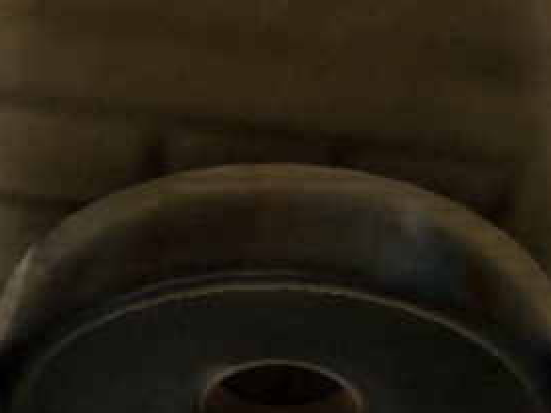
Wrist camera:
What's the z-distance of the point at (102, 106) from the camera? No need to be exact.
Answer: 0.13 meters
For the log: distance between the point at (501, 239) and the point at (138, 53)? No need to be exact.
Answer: 0.03 meters
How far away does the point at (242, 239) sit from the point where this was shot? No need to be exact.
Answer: 0.11 meters
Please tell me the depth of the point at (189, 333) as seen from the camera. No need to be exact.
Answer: 0.12 meters
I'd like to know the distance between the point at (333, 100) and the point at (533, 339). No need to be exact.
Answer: 0.02 meters
